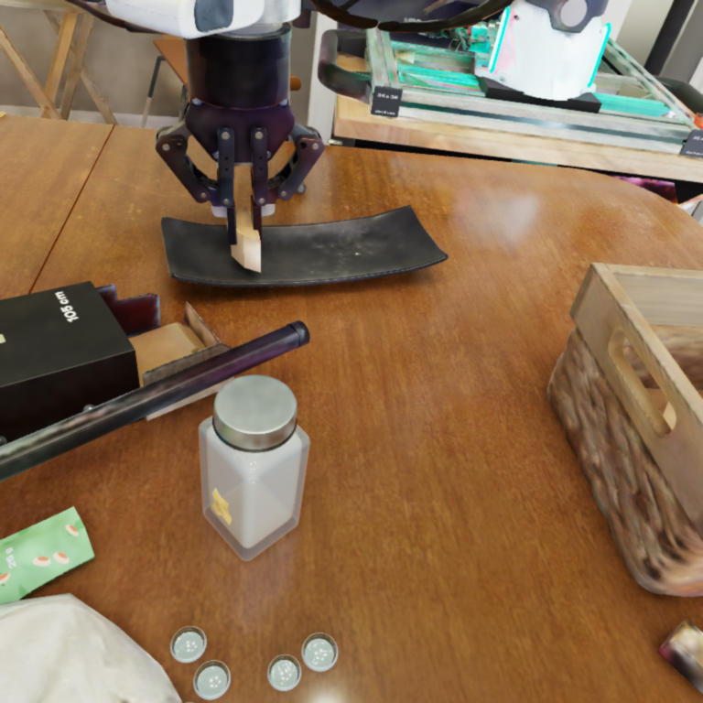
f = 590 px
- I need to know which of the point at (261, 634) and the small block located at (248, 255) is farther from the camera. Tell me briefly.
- the small block located at (248, 255)
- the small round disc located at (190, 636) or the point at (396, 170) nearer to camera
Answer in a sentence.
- Pretty sure it's the small round disc located at (190, 636).
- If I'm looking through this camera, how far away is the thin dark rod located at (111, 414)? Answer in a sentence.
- It's roughly 343 mm from the lens.
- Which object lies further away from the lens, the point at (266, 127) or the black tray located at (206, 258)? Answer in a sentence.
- The black tray located at (206, 258) is the more distant one.
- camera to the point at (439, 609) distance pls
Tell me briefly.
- Depth: 337 mm.
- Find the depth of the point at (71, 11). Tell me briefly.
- Around 1580 mm.
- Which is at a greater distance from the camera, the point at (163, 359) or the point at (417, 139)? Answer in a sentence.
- It would be the point at (417, 139).
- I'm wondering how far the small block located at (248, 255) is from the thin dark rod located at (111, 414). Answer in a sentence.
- It's about 217 mm.
